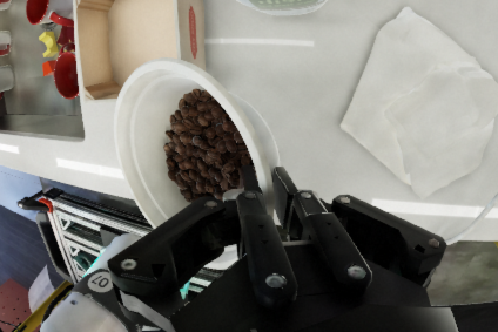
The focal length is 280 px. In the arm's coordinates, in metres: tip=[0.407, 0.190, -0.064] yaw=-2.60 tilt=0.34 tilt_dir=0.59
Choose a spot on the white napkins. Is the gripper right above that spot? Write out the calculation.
White napkins: at (409, 109)
Spot straight below the gripper: (262, 176)
Gap right in the image ~ 0.137 m
Gap up in the image ~ 0.032 m
Image right, in the arm's axes = (cos(yaw), sin(yaw)) = (cos(-2.60), sin(-2.60)) = (-0.857, -0.516)
Image up, in the arm's axes = (-sin(yaw), cos(yaw)) = (0.516, -0.857)
Move = gap right * image right + gap up * image up = 0.137 * (-0.857, -0.516) + 0.032 * (0.516, -0.857) = (-0.101, -0.098) m
Target = tip + move = (0.407, 0.190) + (-0.101, -0.098) = (0.306, 0.092) m
Distance to move = sqrt((-0.101)**2 + (-0.098)**2) = 0.141 m
Lined up (within 0.02 m)? 0.141 >= 0.02, so no
